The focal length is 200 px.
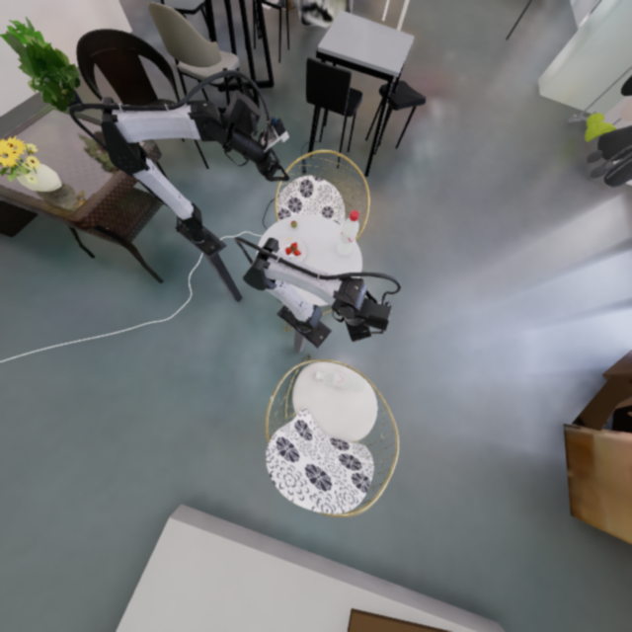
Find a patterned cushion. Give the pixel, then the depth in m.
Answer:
(345, 481), 0.672 m

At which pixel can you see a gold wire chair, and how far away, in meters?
(383, 486), 0.702 meters

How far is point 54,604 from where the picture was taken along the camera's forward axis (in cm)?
99.1

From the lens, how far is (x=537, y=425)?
1.534 meters

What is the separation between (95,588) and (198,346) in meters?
1.254

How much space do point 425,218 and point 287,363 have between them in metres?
1.975

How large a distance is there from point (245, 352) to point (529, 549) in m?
2.206

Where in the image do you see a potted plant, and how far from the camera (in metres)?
(35, 55), 0.868 metres

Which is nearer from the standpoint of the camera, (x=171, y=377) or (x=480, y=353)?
(x=171, y=377)

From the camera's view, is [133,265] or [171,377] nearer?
[171,377]

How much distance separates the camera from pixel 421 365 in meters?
1.582

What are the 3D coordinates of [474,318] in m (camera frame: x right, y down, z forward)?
(1.373, 0.021, 1.772)

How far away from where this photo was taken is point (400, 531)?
123.3 cm

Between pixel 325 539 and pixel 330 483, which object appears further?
pixel 325 539

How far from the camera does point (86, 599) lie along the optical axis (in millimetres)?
1007

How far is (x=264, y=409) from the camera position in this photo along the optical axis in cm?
136.4

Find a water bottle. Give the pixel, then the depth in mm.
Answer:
(329, 379), 942 mm

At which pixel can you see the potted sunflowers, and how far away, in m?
[32, 175], 0.886 m

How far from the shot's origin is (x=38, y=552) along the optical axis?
1040 millimetres

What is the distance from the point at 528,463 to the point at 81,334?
3.221 m

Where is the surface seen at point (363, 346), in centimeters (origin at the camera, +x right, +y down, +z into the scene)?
(37.0, 23.3, 158.1)

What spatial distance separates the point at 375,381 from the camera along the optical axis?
4.935ft
